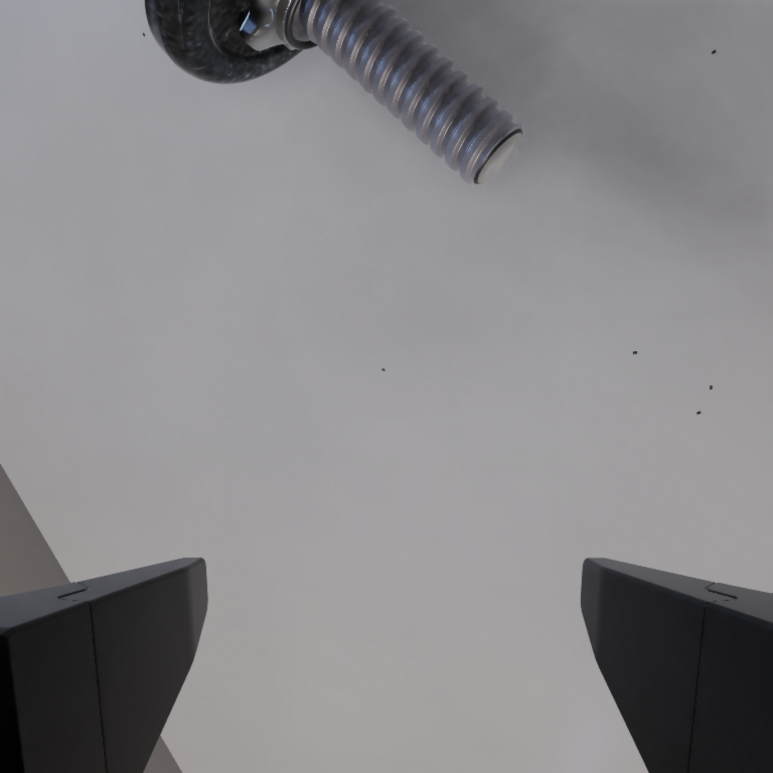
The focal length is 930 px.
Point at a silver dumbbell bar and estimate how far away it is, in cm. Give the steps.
Position in the image: (415, 97)
Endpoints: (382, 105), (435, 45)
Apparent size = √((435 − 382)² + (105 − 45)²) = 80 px
Physical size ≈ 2.5 cm
Distance from the camera = focal length × physical size ÷ apparent size = 930 × 2.5 ÷ 80 = 29.1 cm
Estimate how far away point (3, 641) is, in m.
0.101
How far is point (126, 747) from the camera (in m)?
0.135
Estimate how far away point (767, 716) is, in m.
0.107
